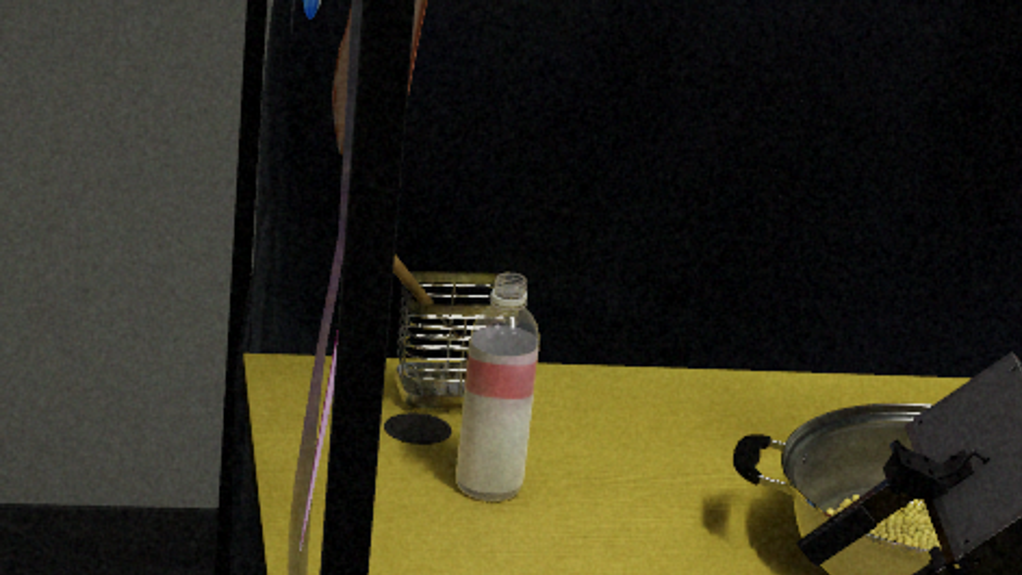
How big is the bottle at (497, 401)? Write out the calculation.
True span ≈ 19.9 cm
Edge pixels: (486, 500), (512, 273)
Span in pixels = √((512 − 486)² + (500 − 273)²) = 228 px
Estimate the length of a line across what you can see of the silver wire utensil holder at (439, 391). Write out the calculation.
True span ≈ 12.9 cm
Edge pixels: (440, 407), (450, 271)
Span in pixels = √((450 − 440)² + (407 − 271)²) = 136 px
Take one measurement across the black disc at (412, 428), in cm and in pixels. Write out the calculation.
True span ≈ 6.0 cm
Edge pixels: (384, 428), (450, 428)
Span in pixels = 450 − 384 = 66 px
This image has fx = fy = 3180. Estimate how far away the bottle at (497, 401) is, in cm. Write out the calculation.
Distance from the camera = focal length × true span ÷ span in pixels = 3180 × 19.9 ÷ 228 = 277.6 cm
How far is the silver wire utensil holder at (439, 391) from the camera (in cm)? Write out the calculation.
Distance from the camera = focal length × true span ÷ span in pixels = 3180 × 12.9 ÷ 136 = 301.6 cm
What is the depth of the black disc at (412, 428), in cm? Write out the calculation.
Distance from the camera = focal length × true span ÷ span in pixels = 3180 × 6.0 ÷ 66 = 289.1 cm
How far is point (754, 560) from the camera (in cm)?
271.5
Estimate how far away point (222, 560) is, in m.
3.632
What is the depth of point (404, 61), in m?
1.301
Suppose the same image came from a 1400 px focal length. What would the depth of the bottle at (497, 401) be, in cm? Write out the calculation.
Distance from the camera = focal length × true span ÷ span in pixels = 1400 × 19.9 ÷ 228 = 122.2 cm
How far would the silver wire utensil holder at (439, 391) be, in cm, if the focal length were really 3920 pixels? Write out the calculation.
Distance from the camera = focal length × true span ÷ span in pixels = 3920 × 12.9 ÷ 136 = 371.8 cm
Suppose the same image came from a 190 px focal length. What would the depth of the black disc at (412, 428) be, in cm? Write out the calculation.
Distance from the camera = focal length × true span ÷ span in pixels = 190 × 6.0 ÷ 66 = 17.3 cm
